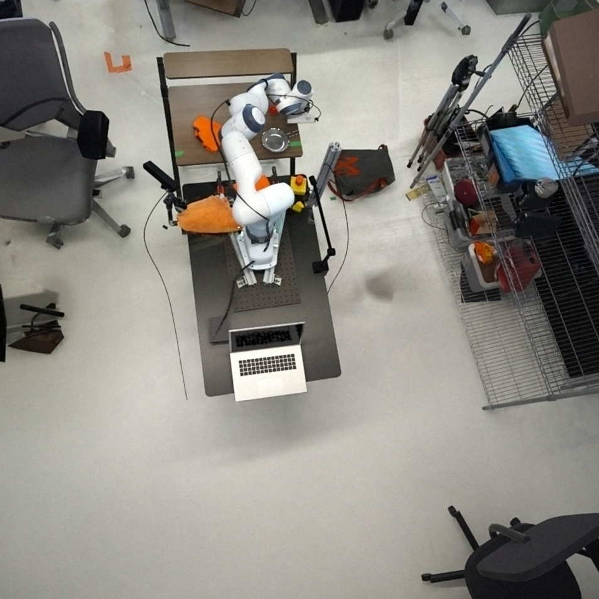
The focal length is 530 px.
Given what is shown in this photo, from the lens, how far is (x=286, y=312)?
236.7cm

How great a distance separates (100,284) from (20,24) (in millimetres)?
1351

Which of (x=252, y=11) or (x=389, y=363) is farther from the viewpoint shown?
(x=252, y=11)

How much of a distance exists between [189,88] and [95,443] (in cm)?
190.9

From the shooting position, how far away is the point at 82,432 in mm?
2816

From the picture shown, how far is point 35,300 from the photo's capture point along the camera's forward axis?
2.975 metres

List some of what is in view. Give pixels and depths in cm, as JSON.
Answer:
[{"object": "round metal dish", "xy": [279, 142], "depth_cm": 265.0}, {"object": "laptop", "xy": [270, 349], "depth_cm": 229.7}, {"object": "grey office chair", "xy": [6, 87], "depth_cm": 252.6}]

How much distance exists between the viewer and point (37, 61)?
8.026 ft

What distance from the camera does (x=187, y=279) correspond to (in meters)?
3.122

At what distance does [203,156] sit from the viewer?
257.4 cm

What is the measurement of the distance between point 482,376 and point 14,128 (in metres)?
2.944

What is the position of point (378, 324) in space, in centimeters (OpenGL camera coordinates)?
(47.9, -15.3, -319.7)

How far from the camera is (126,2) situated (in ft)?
11.845

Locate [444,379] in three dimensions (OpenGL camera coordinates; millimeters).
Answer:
(869, -480, -3154)

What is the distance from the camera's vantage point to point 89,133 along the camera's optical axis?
8.182 feet

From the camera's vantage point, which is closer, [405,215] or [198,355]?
[198,355]

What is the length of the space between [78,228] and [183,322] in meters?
0.849

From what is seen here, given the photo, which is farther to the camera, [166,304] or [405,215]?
[405,215]
